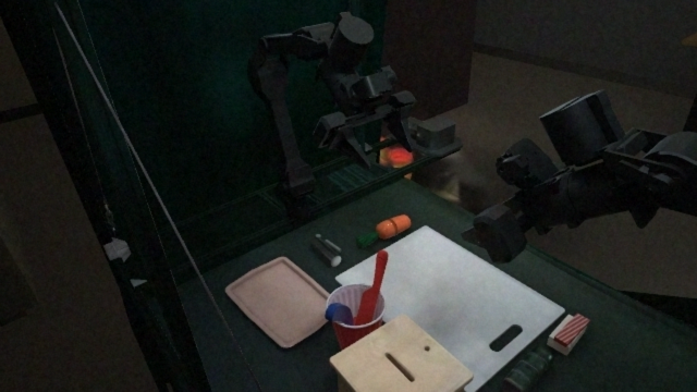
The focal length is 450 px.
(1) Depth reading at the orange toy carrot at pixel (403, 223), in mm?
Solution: 1077 mm.
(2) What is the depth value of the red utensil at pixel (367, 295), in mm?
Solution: 786 mm.
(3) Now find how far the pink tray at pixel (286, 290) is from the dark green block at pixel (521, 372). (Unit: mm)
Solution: 468 mm.
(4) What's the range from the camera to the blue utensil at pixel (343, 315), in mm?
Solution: 715 mm.
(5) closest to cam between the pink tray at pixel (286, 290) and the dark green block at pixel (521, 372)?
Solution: The dark green block.
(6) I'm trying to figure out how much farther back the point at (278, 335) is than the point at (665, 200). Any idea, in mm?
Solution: 423 mm.
